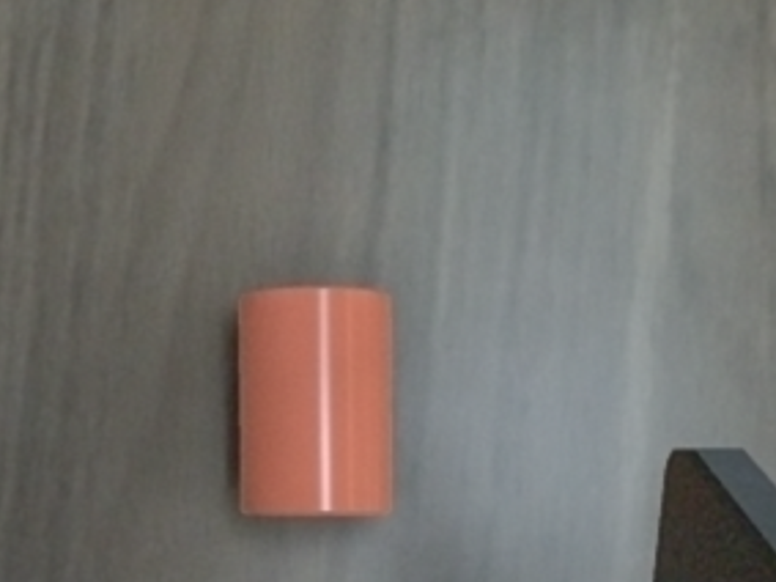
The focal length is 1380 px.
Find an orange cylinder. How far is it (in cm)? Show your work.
Location: (324, 333)
Edges: (315, 286), (315, 516)
Apparent span = 516 - 286 = 230 px
Physical span ≈ 3.6 cm
Distance = focal length · physical span / apparent span = 1380 · 3.6 / 230 = 21.6 cm
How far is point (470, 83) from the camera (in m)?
0.243
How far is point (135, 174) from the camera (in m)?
0.244
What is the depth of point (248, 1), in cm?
24.5
